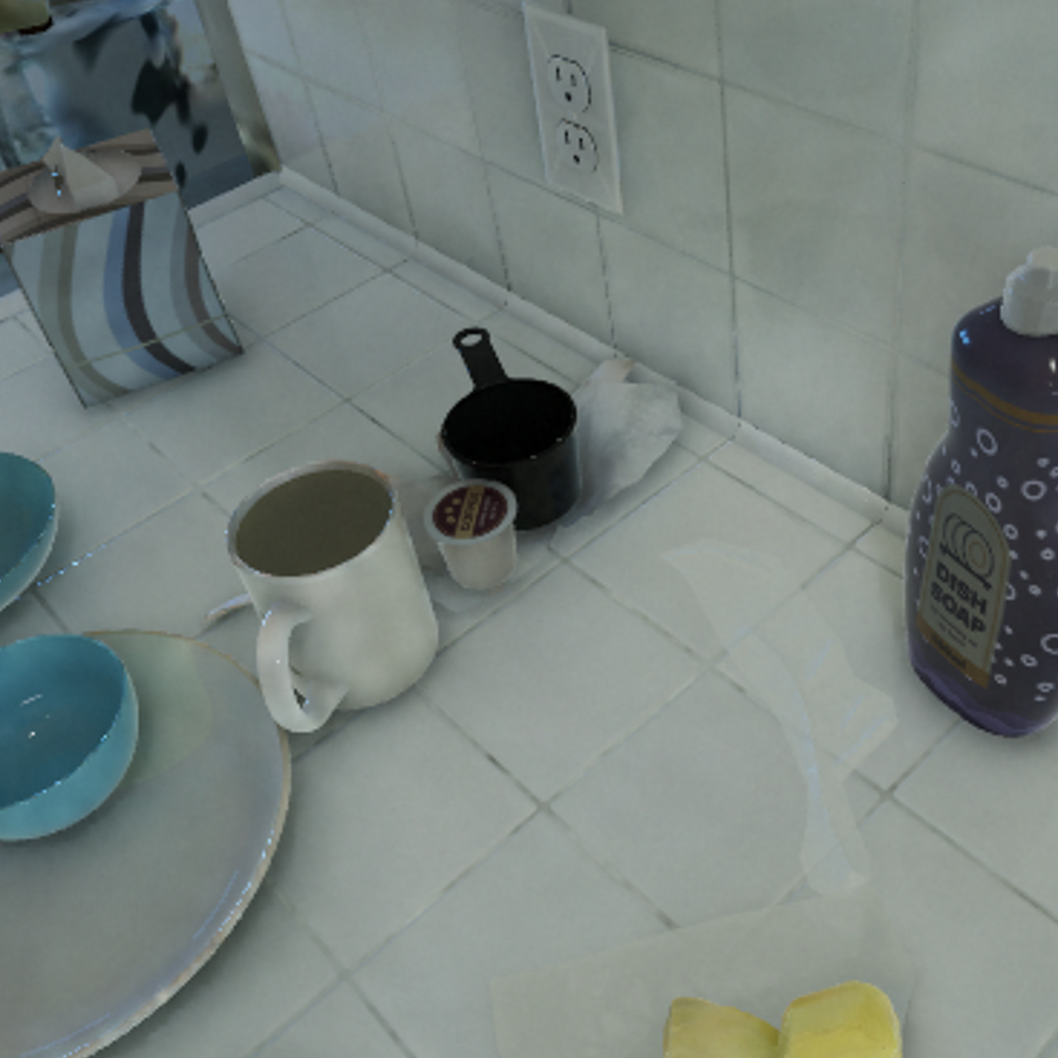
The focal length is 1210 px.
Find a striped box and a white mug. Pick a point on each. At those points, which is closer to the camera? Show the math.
Striped box: at (113, 295), depth: about 79.2 cm
White mug: at (376, 629), depth: about 58.2 cm
Depths: 58.2 < 79.2
Closer: white mug
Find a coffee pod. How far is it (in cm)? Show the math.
Position in the image: (456, 517)
Edges: (469, 478), (469, 587)
Span in pixels = 587 - 478 = 109 px
Actual span: about 5.9 cm
Distance = focal length * actual span / span in pixels = 1210 * 5.9 / 109 = 65.5 cm
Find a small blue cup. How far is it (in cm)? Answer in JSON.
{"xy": [12, 753], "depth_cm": 59.9}
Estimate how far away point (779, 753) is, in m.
0.57
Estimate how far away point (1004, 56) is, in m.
0.47
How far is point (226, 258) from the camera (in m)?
0.96
